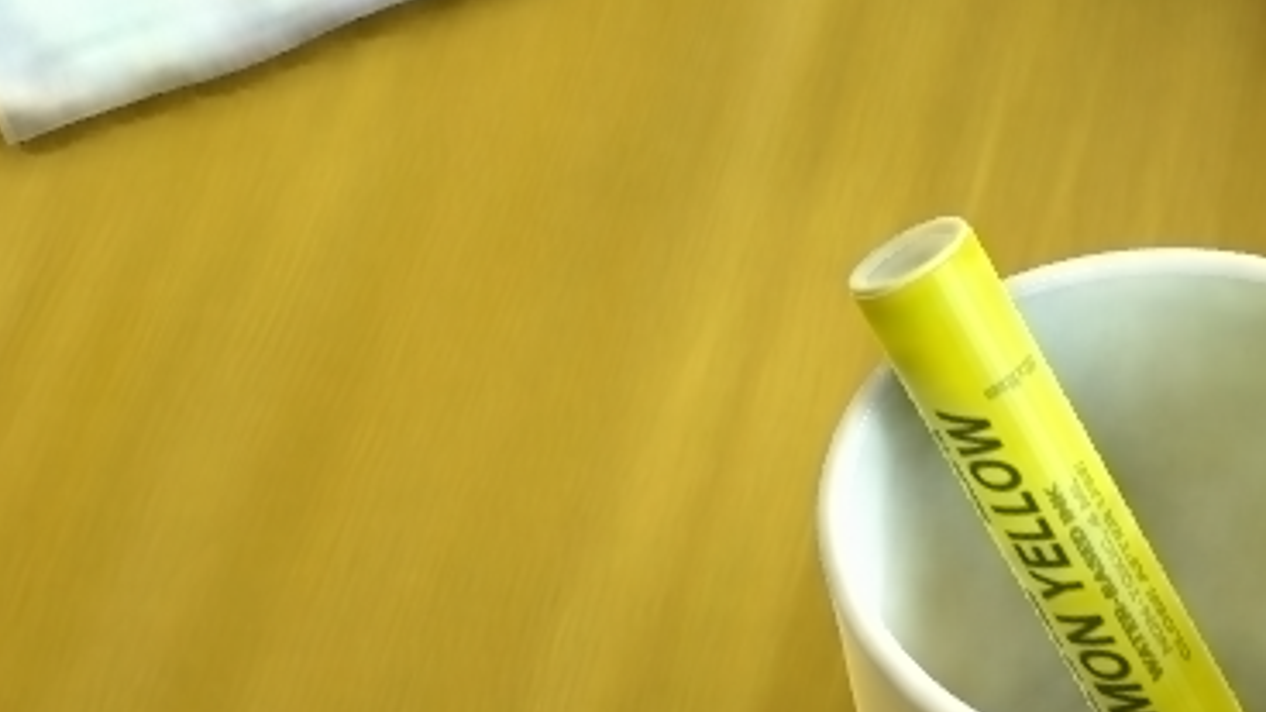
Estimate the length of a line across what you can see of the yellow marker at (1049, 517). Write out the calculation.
Actual span ≈ 1.8 cm
Opposite edges: (1000, 546), (1114, 481)
Span in the image = √((1114 - 1000)² + (546 - 481)²) = 131 px
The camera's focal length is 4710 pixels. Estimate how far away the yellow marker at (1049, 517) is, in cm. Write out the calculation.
Depth = focal length × actual span / span in the image = 4710 × 1.8 / 131 = 64.7 cm
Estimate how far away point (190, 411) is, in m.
0.763
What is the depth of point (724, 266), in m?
0.781
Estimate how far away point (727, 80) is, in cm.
81.2
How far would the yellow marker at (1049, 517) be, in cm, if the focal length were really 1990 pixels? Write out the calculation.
Depth = focal length × actual span / span in the image = 1990 × 1.8 / 131 = 27.3 cm
